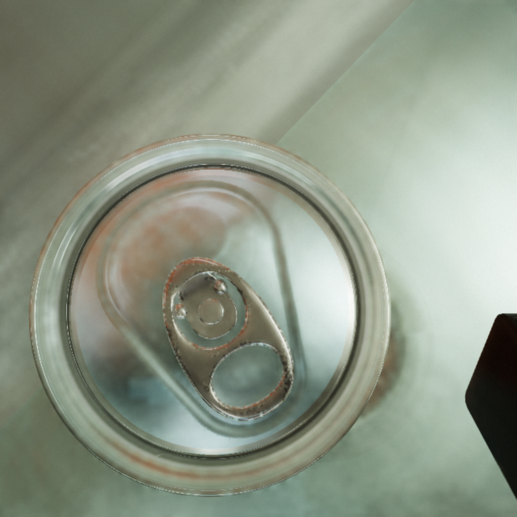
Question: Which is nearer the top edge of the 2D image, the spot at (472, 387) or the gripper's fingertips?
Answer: the gripper's fingertips

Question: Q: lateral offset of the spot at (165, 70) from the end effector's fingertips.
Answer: left 27 mm

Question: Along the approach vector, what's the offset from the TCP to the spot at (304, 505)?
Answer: approximately 22 mm

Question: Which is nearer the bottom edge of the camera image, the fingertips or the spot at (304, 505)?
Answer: the spot at (304, 505)

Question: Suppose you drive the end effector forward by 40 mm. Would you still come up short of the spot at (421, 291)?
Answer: yes

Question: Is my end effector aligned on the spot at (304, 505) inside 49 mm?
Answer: no

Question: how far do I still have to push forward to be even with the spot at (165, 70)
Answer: approximately 89 mm

